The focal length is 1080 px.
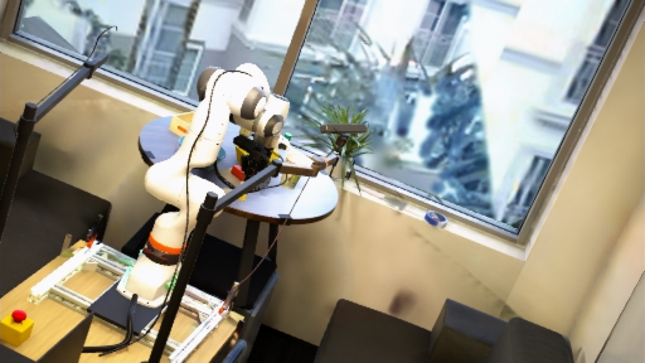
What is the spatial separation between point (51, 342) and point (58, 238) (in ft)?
4.544

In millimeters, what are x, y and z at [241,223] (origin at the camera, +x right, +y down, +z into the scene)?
(-362, 188, 4806)

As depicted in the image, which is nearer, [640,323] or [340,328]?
[640,323]

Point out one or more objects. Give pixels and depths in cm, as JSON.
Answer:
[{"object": "blue ring", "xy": [430, 214], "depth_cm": 470.5}, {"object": "emergency stop switch", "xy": [15, 327], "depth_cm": 289.4}]

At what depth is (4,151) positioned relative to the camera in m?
4.528

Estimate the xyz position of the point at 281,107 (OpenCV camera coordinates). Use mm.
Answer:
(-138, -249, 3647)

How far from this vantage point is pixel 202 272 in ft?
13.210

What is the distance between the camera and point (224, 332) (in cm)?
335.9

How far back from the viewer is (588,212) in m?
4.510

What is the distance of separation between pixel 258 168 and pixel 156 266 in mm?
632

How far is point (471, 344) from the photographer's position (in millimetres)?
4473

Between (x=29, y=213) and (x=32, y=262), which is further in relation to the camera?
(x=29, y=213)

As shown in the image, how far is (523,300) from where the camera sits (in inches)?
185.37

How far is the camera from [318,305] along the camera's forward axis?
4.891m

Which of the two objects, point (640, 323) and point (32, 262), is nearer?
point (640, 323)

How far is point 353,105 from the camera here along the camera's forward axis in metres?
4.673

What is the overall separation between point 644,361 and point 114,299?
174.1cm

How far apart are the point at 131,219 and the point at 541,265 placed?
183.3cm
